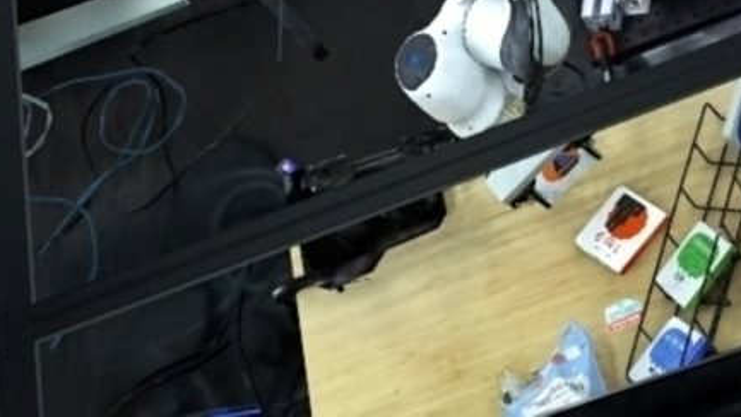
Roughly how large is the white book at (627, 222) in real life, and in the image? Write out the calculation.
Physical size ~ 10.0 cm
Edge pixels: (597, 259), (645, 201)
Apparent size = sqrt((645 - 597)**2 + (259 - 201)**2) = 75 px
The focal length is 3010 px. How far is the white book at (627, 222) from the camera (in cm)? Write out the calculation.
Depth = focal length * physical size / apparent size = 3010 * 10.0 / 75 = 401.3 cm
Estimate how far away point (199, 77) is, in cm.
550.5
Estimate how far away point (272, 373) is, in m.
5.081
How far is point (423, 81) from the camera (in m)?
3.661
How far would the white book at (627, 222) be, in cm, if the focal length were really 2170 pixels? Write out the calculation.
Depth = focal length * physical size / apparent size = 2170 * 10.0 / 75 = 289.3 cm
